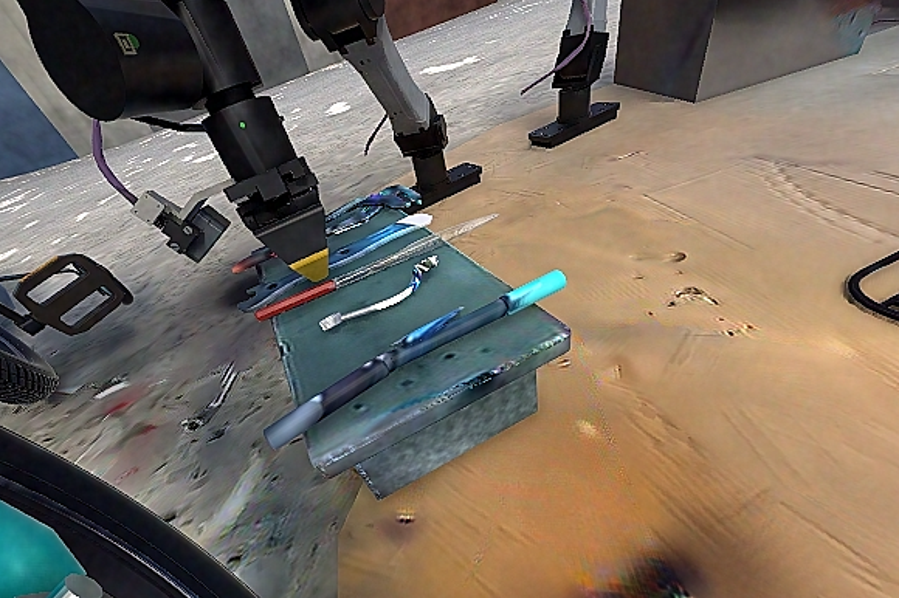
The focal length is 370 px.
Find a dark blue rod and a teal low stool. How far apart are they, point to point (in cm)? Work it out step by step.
Dark blue rod: at (360, 377), depth ≈ 24.5 cm
Teal low stool: at (475, 383), depth ≈ 23.5 cm
Gap in the image plane ≈ 7.5 cm
Depth gap = 24.5 − 23.5 = 1.0 cm
Total distance = √(gap in the image plane² + depth gap²) = √(7.5² + 1.0²) = 7.6 cm
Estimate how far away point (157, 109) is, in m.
0.224
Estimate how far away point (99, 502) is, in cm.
20.7
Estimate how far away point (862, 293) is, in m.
0.323
